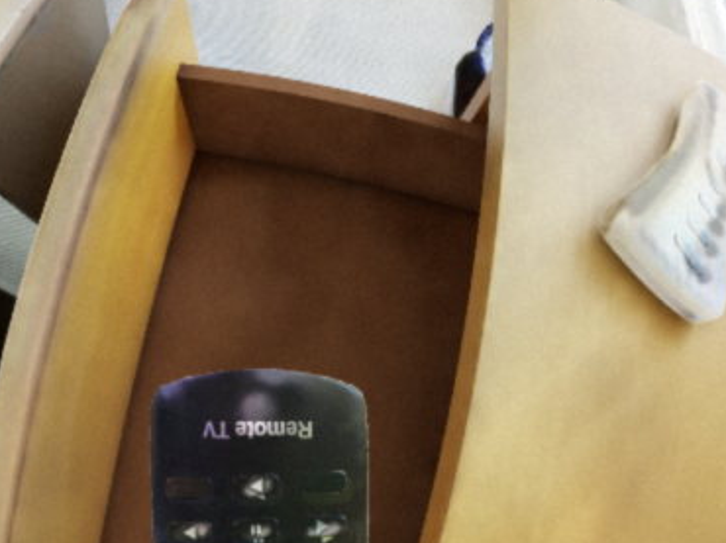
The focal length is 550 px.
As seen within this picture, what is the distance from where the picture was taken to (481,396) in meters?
0.189

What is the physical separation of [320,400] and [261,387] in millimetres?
13

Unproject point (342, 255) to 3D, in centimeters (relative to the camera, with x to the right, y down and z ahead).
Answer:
(-1.6, -1.2, 42.4)

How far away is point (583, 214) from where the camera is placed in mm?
217

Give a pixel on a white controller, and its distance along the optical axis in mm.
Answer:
(668, 230), 198 mm

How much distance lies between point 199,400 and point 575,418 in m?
0.145

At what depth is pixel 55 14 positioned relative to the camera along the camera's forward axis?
0.918 ft

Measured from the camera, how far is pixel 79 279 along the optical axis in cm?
24.1

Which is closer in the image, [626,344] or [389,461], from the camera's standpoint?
[626,344]

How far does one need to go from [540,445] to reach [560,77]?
0.162 metres

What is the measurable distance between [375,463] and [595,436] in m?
0.224

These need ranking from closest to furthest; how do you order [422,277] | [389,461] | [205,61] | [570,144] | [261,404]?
1. [261,404]
2. [570,144]
3. [389,461]
4. [422,277]
5. [205,61]

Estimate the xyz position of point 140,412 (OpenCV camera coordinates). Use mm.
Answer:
(-163, 102, 367)

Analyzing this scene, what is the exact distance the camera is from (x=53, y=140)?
33.6 cm

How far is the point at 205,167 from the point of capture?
42.7cm

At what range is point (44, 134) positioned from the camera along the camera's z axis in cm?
32.0

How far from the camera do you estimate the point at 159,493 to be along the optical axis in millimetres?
107

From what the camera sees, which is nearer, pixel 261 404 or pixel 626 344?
pixel 261 404
